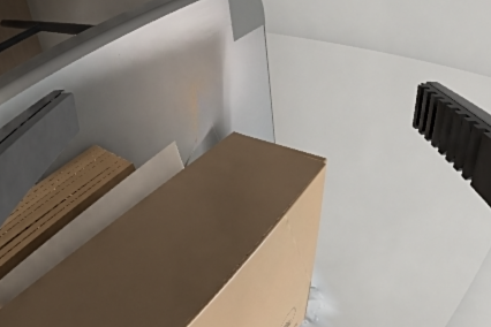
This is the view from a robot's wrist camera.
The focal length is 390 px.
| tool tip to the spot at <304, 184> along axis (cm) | 12.4 |
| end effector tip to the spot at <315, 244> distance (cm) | 24.4 |
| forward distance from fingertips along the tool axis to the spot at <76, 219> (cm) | 12.5 |
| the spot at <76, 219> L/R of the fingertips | left |
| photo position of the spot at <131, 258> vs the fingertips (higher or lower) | lower |
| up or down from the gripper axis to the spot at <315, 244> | down |
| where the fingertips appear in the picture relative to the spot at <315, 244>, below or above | above |
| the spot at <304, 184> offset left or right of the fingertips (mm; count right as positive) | 41 |
